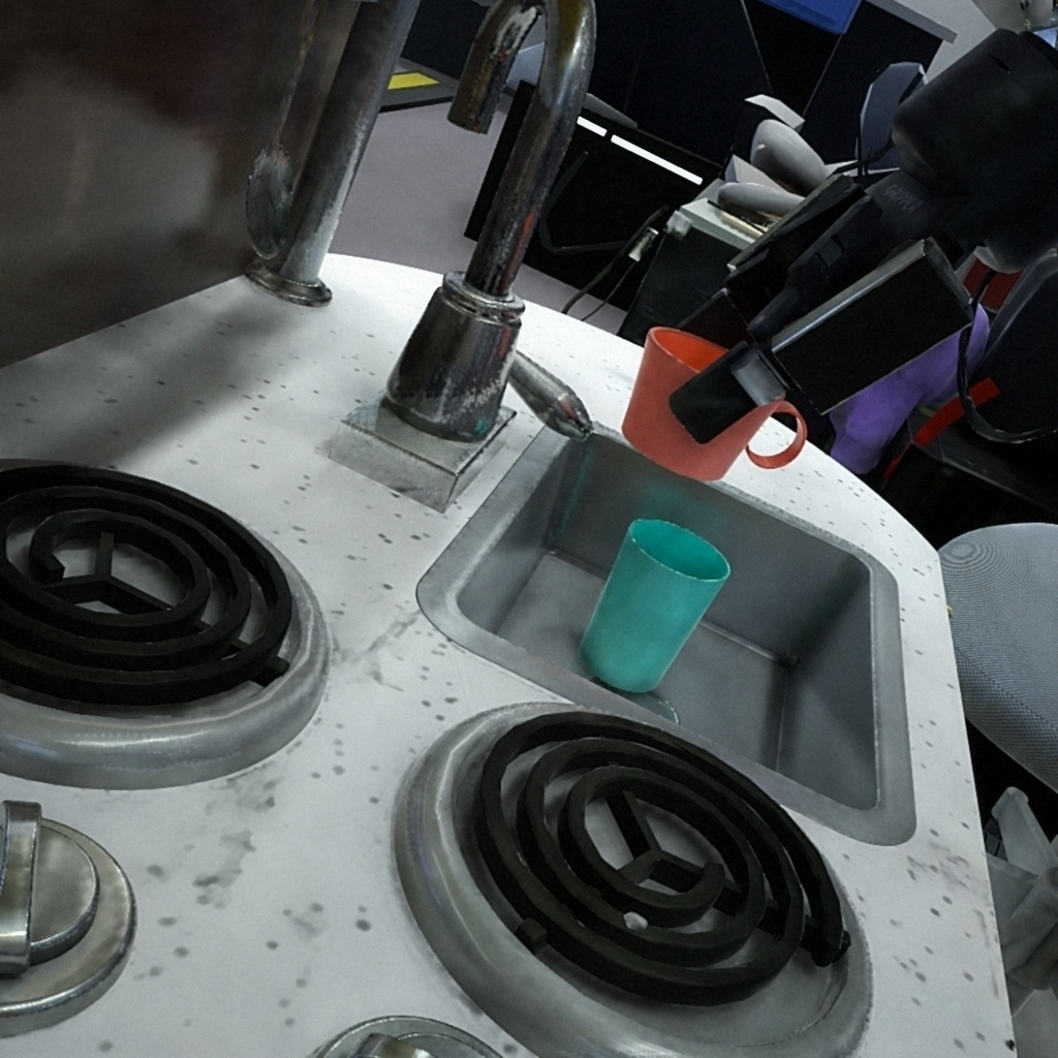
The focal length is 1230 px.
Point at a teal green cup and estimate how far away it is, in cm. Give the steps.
Pixel: (681, 582)
Opposite edges: (621, 689), (687, 530)
Apparent size = sqrt((687 - 621)^2 + (689 - 530)^2) = 172 px
Actual size ≈ 7.8 cm
Depth = focal length * actual size / apparent size = 1230 * 7.8 / 172 = 55.8 cm
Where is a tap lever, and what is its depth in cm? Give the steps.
Pixel: (540, 383)
Opposite edges: (532, 413), (562, 382)
Apparent size = sqrt((562 - 532)^2 + (413 - 382)^2) = 43 px
Actual size ≈ 1.9 cm
Depth = focal length * actual size / apparent size = 1230 * 1.9 / 43 = 54.3 cm
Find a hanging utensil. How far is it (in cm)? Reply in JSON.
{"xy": [260, 222], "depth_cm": 45.0}
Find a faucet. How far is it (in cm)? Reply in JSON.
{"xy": [548, 102], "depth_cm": 44.6}
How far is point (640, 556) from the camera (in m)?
0.520
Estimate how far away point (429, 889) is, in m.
0.290
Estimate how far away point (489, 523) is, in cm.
48.2
